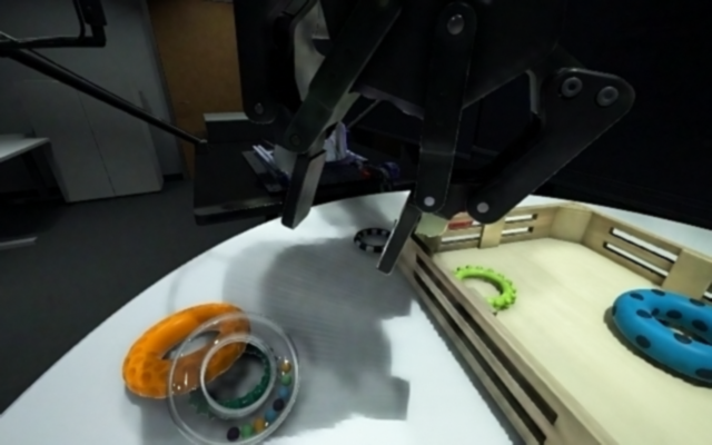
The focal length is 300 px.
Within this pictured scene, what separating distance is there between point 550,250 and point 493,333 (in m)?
0.26

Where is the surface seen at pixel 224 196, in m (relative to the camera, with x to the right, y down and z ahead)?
(-0.284, -0.056, 0.646)

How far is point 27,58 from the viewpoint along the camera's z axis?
0.56 m

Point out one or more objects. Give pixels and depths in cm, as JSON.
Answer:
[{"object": "clear donut toy", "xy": [189, 413], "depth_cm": 16.6}, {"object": "blue donut toy", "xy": [649, 307], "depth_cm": 27.3}, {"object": "green donut toy", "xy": [510, 290], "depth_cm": 31.0}]

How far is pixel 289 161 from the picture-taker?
13.4 cm

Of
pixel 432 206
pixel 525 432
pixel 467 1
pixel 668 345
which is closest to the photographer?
pixel 467 1

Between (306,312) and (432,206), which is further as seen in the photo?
(306,312)

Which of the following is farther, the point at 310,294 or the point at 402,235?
the point at 310,294

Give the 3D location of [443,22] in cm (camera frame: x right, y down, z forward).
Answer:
(2.6, -6.0, 9.0)

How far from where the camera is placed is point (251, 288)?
1.061 feet

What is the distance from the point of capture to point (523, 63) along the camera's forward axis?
9.5 centimetres

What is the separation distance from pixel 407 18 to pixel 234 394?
9.76 inches

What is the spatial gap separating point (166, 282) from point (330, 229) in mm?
217

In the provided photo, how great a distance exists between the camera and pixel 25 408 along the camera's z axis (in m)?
0.20

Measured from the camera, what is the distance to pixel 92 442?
0.19 metres

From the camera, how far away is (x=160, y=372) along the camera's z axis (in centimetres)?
19.5

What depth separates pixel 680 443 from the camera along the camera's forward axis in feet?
0.63
